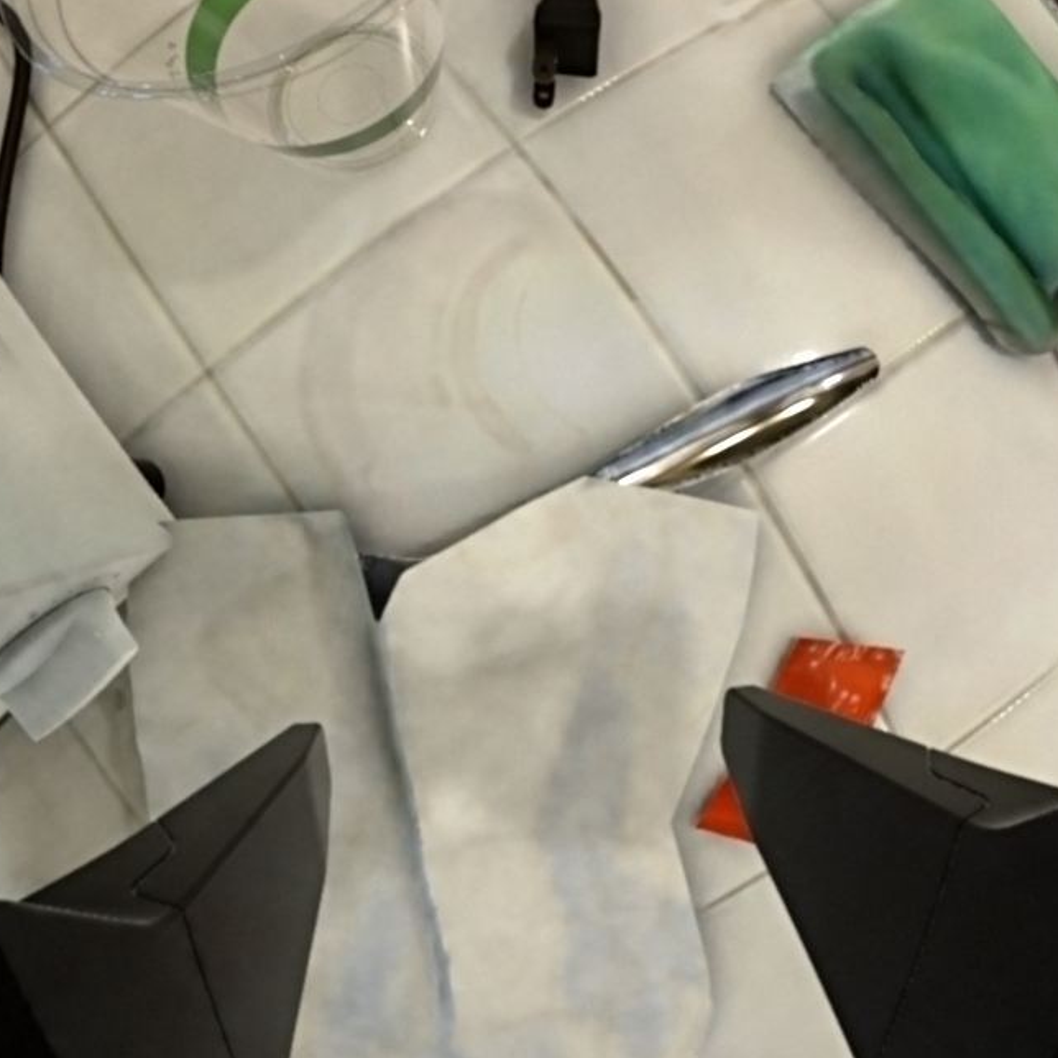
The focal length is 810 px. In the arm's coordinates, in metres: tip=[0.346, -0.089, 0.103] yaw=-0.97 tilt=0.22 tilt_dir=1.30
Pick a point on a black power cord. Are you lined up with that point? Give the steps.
Black power cord: at (559, 48)
Spot straight below the gripper: (538, 609)
Offset right in the picture ≈ 0.018 m
Offset up in the picture ≈ 0.152 m
Picture right, in the arm's axes = (cos(yaw), sin(yaw)) = (cos(-0.97), sin(-0.97)) = (0.565, -0.825)
Picture up, in the arm's axes = (-sin(yaw), cos(yaw)) = (0.825, 0.565)
Move = offset right × picture right + offset up × picture up = 0.018 × (0.565, -0.825) + 0.152 × (0.825, 0.565) = (0.136, 0.071) m
New position = tip + move = (0.346, -0.089) + (0.136, 0.071) = (0.482, -0.018) m
Distance to move = √(0.136² + 0.071²) = 0.153 m
Lined up (within 0.02 m)? 0.153 ≥ 0.02, so no
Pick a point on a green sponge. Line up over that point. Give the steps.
Green sponge: at (971, 114)
Spot straight below the gripper: (538, 609)
Offset right in the picture ≈ 0.142 m
Offset up in the picture ≈ 0.136 m
Picture right, in the arm's axes = (cos(yaw), sin(yaw)) = (cos(-0.97), sin(-0.97)) = (0.565, -0.825)
Picture up, in the arm's axes = (-sin(yaw), cos(yaw)) = (0.825, 0.565)
Move = offset right × picture right + offset up × picture up = 0.142 × (0.565, -0.825) + 0.136 × (0.825, 0.565) = (0.192, -0.040) m
New position = tip + move = (0.346, -0.089) + (0.192, -0.040) = (0.538, -0.129) m
Distance to move = √(0.192² + (-0.040)²) = 0.196 m
Lined up before moving (within 0.02 m)? 0.196 ≥ 0.02, so no
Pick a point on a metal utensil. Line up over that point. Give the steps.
Metal utensil: at (669, 455)
Spot straight below the gripper: (538, 609)
Offset right in the picture ≈ 0.037 m
Offset up in the picture ≈ 0.036 m
Picture right, in the arm's axes = (cos(yaw), sin(yaw)) = (cos(-0.97), sin(-0.97)) = (0.565, -0.825)
Picture up, in the arm's axes = (-sin(yaw), cos(yaw)) = (0.825, 0.565)
Move = offset right × picture right + offset up × picture up = 0.037 × (0.565, -0.825) + 0.036 × (0.825, 0.565) = (0.051, -0.010) m
New position = tip + move = (0.346, -0.089) + (0.051, -0.010) = (0.397, -0.099) m
Distance to move = √(0.051² + (-0.010)²) = 0.052 m
Lined up before moving (within 0.02 m)? 0.052 ≥ 0.02, so no
